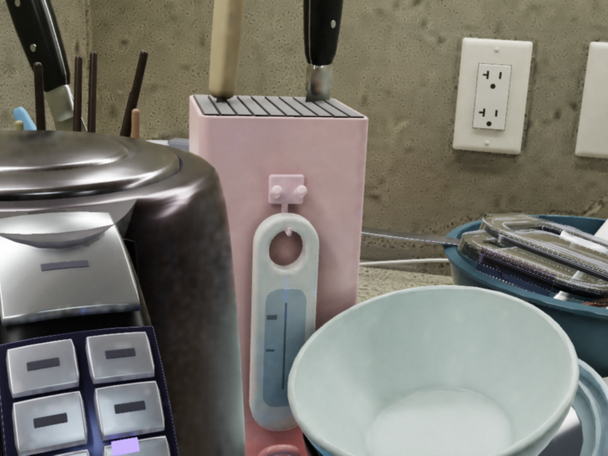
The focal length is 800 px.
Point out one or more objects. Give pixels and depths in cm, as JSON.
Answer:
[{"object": "dark brown stick", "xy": [135, 101], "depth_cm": 43.0}, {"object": "black handled knife", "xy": [329, 26], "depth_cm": 49.7}, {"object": "beige handled knife", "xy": [222, 16], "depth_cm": 47.6}, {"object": "thermometer", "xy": [282, 333], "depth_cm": 46.9}]

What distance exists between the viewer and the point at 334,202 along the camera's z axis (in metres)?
0.469

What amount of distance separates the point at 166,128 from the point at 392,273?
12.07 inches

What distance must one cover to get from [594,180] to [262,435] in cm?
50.3

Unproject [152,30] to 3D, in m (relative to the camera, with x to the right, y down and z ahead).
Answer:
(-0.168, -0.219, 0.903)

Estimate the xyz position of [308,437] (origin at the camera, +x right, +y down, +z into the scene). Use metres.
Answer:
(0.002, 0.101, 0.390)

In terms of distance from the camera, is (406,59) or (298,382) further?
(406,59)

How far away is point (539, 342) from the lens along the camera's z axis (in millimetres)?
438

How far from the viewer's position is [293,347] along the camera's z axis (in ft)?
1.553

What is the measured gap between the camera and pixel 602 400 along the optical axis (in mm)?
425

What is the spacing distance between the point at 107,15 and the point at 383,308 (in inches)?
22.85

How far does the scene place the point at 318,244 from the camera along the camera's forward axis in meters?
0.459

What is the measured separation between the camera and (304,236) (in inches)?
17.95

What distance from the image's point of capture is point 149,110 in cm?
92.9

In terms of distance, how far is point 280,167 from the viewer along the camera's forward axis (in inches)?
18.00

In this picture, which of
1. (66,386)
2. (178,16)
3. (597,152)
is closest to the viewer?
(66,386)

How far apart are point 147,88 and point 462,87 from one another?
0.355 meters

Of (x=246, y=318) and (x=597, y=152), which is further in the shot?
(x=597, y=152)
